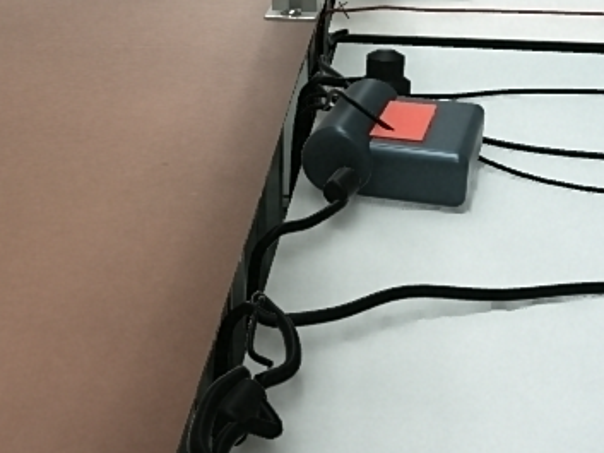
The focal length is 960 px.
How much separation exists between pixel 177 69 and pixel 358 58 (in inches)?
6.01

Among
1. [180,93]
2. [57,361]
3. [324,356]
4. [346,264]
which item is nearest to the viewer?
[57,361]

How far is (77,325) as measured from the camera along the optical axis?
361mm

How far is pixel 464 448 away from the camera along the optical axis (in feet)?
1.047

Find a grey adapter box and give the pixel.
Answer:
[423, 151]

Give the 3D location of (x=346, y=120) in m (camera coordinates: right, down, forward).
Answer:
(0.023, -0.055, 0.492)

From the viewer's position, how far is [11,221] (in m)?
0.441

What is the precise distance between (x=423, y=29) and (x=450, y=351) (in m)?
0.510

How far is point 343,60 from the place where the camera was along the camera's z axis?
28.95 inches

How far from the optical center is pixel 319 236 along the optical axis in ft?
1.504

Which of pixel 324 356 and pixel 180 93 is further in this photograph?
pixel 180 93

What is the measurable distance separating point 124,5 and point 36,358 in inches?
22.02

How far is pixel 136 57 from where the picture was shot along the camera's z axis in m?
0.692

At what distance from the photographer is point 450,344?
1.231 ft

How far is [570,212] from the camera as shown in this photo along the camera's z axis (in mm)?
487

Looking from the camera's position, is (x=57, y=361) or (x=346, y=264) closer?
(x=57, y=361)

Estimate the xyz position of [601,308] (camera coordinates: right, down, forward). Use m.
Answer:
(0.125, 0.034, 0.401)
